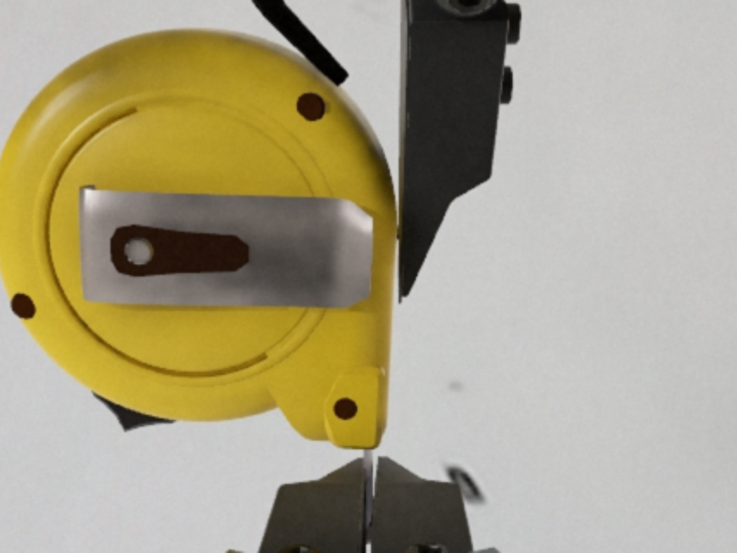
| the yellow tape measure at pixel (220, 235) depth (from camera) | 13.1 centimeters |
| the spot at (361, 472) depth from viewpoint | 14.8 centimeters |
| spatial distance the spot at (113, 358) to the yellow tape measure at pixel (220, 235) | 2.7 centimeters |
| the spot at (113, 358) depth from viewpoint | 14.1 centimeters |
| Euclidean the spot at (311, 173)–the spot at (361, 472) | 4.9 centimeters |
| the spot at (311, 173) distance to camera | 13.3 centimeters |
